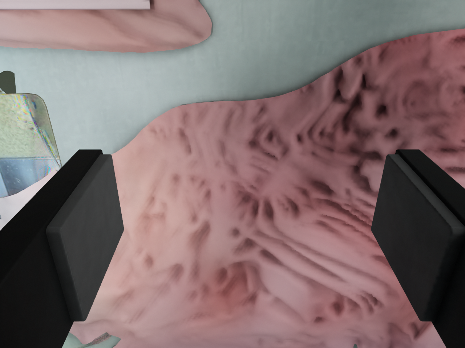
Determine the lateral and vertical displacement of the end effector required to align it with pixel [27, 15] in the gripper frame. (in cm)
To aim the arm at pixel [27, 15], jog it 15.0 cm left and 3.3 cm up.
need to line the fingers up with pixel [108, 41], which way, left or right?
In this image, pixel [108, 41] sits on the gripper's left.
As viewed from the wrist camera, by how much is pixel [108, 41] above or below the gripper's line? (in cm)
Viewed through the wrist-mounted camera, pixel [108, 41] is displaced vertically from the gripper's boresight by 1.4 cm up.
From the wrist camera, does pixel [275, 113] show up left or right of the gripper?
To reach pixel [275, 113], the hand has to go right.
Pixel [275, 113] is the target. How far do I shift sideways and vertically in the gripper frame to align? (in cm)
The sideways and vertical offset from the gripper's axis to pixel [275, 113] is 3.0 cm right and 4.2 cm down.
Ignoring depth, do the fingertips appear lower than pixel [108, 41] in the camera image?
Yes.
